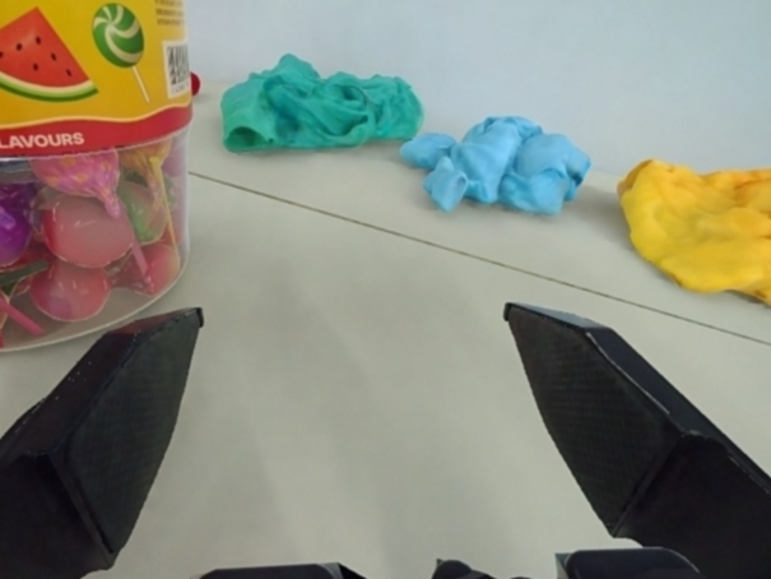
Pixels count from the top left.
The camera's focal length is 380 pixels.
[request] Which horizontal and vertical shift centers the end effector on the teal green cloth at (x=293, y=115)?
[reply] left by 5 centimetres, then up by 2 centimetres
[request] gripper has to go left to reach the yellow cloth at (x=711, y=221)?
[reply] no
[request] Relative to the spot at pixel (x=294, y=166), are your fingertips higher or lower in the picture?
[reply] lower
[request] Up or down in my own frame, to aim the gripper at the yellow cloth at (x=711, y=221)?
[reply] down
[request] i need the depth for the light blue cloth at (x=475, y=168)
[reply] around 37 centimetres
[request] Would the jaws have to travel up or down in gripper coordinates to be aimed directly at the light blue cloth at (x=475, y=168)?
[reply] down
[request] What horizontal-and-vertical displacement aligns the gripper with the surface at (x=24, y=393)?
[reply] left by 12 centimetres, then down by 5 centimetres
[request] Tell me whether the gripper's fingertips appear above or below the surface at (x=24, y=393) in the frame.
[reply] above
